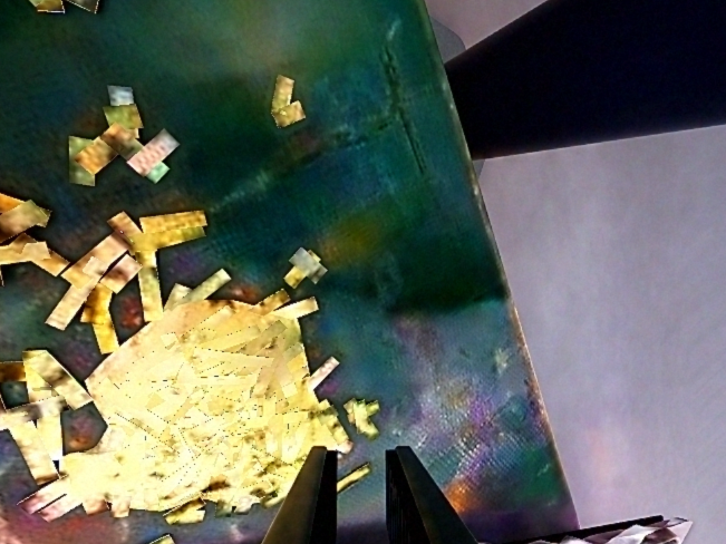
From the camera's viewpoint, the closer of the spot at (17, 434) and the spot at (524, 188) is the spot at (17, 434).
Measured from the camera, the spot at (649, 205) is 135.0 centimetres away.
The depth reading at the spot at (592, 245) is 127.9 centimetres.
